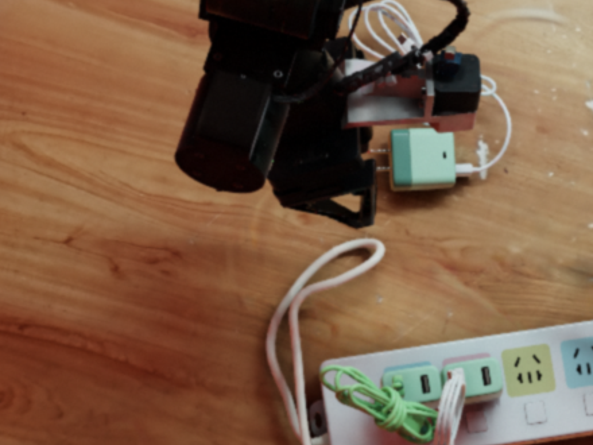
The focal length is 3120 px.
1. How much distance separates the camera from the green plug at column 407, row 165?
2.2 m
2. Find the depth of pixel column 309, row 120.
2.0 m
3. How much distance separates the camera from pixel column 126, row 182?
2.2 m
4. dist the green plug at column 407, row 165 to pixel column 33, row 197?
0.3 m
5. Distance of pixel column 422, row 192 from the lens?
2.2 m
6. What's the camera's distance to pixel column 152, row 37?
2.3 m
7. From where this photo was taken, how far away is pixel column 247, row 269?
2.2 m
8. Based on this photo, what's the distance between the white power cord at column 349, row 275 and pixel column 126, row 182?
0.2 m
